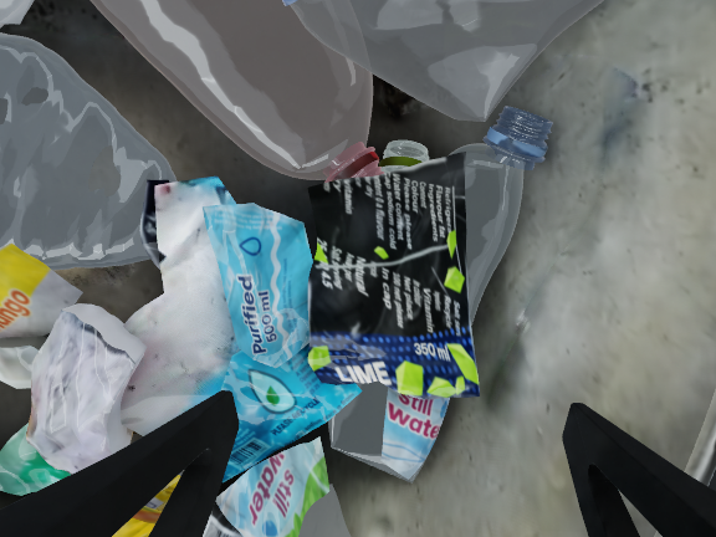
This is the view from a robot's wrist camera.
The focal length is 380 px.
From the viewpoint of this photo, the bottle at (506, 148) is 17 cm away.
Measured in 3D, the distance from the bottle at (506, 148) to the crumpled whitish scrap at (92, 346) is 21 cm.
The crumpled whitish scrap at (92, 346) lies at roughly 18 cm from the camera.
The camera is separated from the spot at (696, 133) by 13 cm.
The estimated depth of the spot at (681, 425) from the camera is 12 cm.
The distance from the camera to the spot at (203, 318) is 20 cm.
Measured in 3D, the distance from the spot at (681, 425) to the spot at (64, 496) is 17 cm.
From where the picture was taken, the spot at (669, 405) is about 13 cm away.
